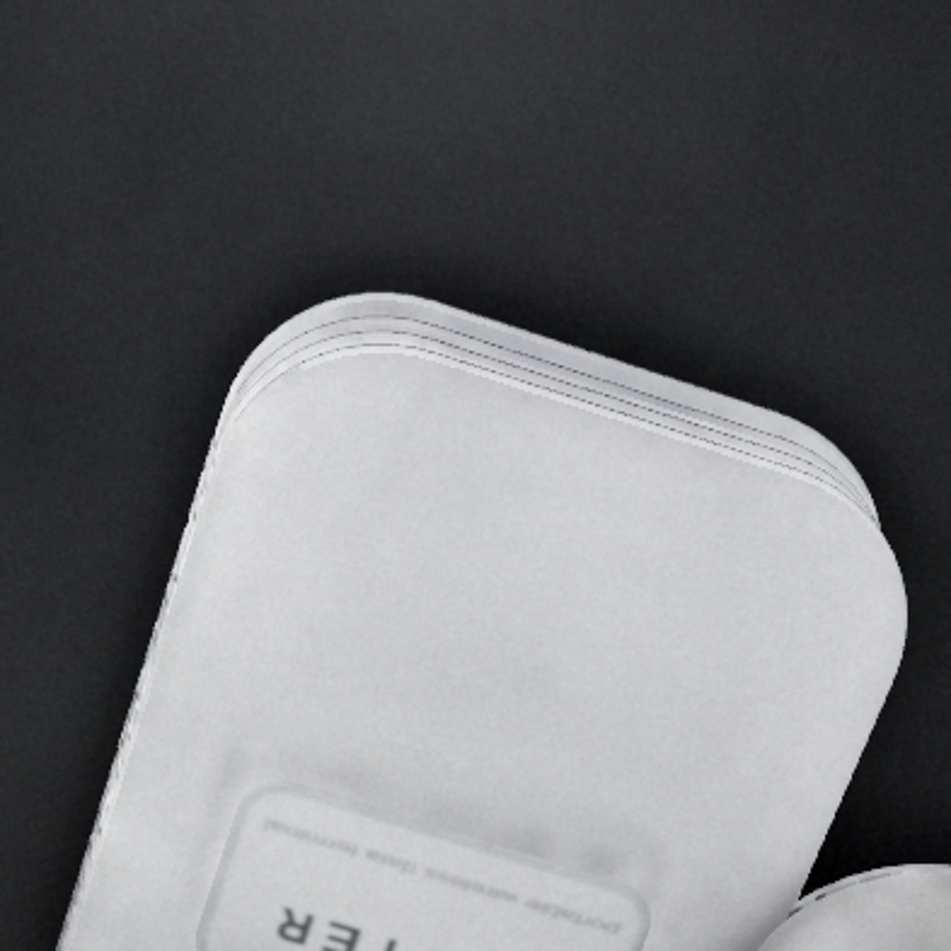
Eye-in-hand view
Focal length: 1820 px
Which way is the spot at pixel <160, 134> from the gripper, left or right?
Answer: left
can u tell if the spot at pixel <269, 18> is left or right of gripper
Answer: left
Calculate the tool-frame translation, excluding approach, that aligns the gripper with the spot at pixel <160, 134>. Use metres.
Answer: 0.02 meters left; 0.02 meters up
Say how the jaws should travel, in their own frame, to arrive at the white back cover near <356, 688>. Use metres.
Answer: 0.01 meters left; 0.02 meters down; 0.03 meters forward
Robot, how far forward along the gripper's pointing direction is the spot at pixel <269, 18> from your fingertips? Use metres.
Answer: 0.05 meters
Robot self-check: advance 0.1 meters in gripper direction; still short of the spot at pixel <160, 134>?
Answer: no
